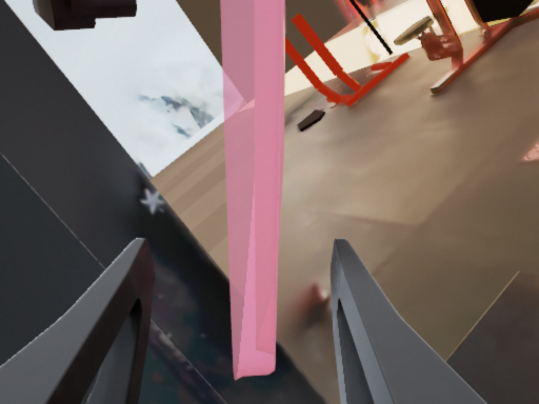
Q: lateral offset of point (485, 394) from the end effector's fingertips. right: 8.7 inches
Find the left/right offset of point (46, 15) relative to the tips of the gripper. left: 2.8 inches
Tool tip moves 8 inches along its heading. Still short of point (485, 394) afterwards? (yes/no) no
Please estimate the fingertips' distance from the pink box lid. 0.8 inches
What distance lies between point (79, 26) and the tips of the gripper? 3.9 inches
